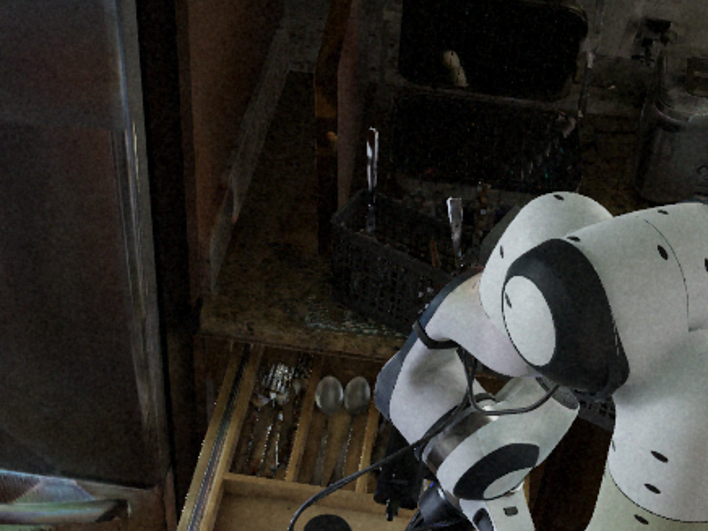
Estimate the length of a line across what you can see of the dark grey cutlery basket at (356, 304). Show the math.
Real span ≈ 16.7 cm
Edge pixels: (364, 314), (410, 206)
Apparent span = sqrt((410 - 364)^2 + (314 - 206)^2) = 117 px
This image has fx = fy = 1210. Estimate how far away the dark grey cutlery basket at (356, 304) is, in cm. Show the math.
Depth = focal length * real span / apparent span = 1210 * 16.7 / 117 = 172.7 cm
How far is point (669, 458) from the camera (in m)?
0.865
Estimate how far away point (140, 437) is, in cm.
166.4
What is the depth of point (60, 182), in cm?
136.0
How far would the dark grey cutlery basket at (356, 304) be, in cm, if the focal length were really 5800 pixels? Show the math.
Depth = focal length * real span / apparent span = 5800 * 16.7 / 117 = 827.9 cm
